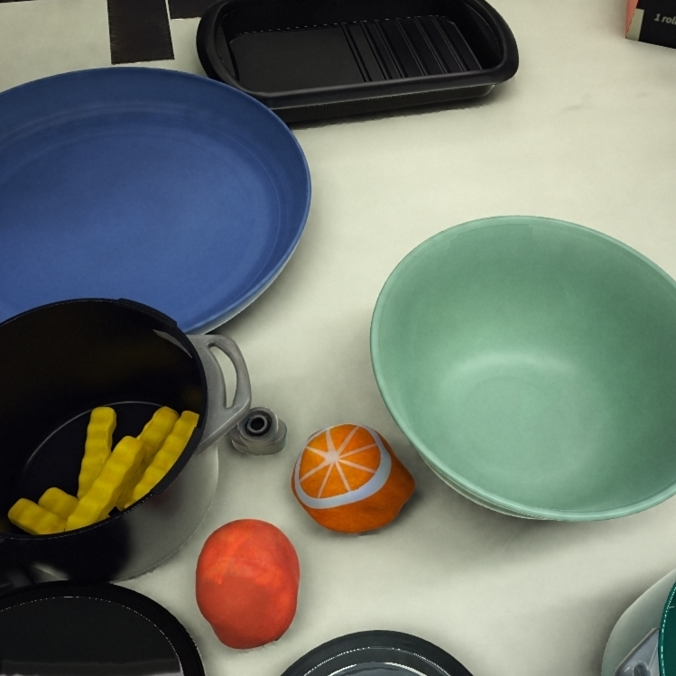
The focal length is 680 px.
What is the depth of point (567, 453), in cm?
37.2
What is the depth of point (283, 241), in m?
0.438
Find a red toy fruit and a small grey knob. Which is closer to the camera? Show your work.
Red toy fruit: pixel (258, 598), depth ≈ 28.5 cm
Small grey knob: pixel (257, 425), depth ≈ 36.7 cm
Depths: 28.5 < 36.7
Closer to the camera: red toy fruit
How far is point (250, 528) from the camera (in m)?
0.298
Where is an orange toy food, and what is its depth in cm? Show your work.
Position in the image: (352, 470)
Edges: (314, 433), (382, 526)
Apparent span = sqrt((382 - 314)^2 + (526 - 433)^2) = 115 px
Physical span ≈ 5.7 cm
Depth = focal length * physical span / apparent span = 680 * 5.7 / 115 = 33.7 cm
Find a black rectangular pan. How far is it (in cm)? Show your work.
Position in the image: (347, 75)
Edges: (201, 63), (515, 39)
Apparent span = sqrt((515 - 201)^2 + (63 - 39)^2) = 315 px
Physical span ≈ 25.2 cm
Depth = focal length * physical span / apparent span = 680 * 25.2 / 315 = 54.4 cm
